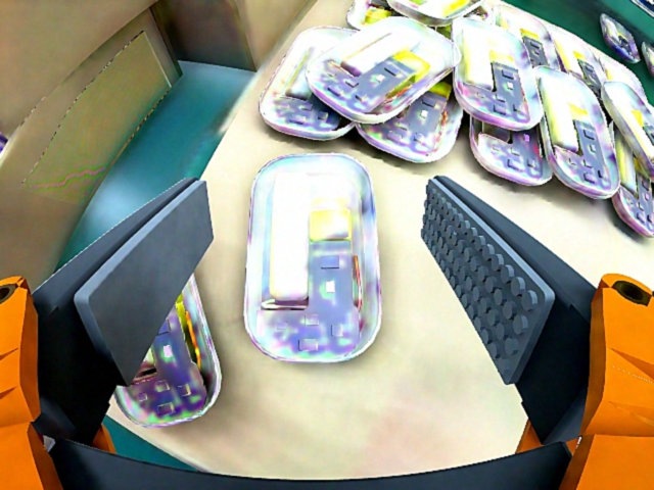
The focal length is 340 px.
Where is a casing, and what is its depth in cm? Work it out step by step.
Position in the image: (294, 312)
Edge pixels: (246, 257), (379, 257)
Apparent span = 379 − 246 = 133 px
Real span ≈ 5.2 cm
Depth = focal length × real span / apparent span = 340 × 5.2 / 133 = 13.3 cm
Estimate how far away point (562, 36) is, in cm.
19.2
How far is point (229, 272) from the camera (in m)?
0.140
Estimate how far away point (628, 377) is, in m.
0.020
